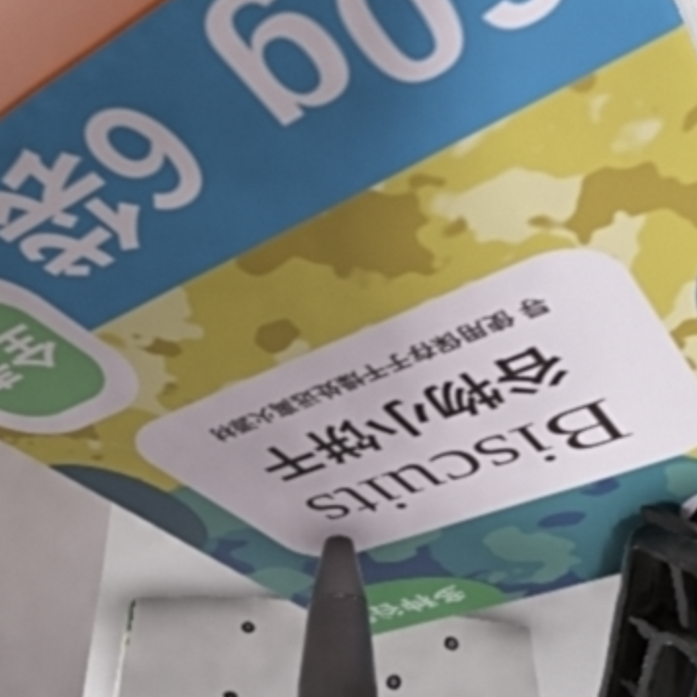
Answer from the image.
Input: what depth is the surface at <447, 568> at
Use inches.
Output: 4.8
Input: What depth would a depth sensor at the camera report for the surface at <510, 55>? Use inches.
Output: 2.5
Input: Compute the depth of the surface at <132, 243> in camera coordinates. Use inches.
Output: 3.1
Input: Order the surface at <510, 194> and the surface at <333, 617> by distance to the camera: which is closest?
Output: surface at <510, 194>
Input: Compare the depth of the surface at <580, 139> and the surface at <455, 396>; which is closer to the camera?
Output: surface at <580, 139>
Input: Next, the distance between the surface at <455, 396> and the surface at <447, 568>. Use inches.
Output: 1.5
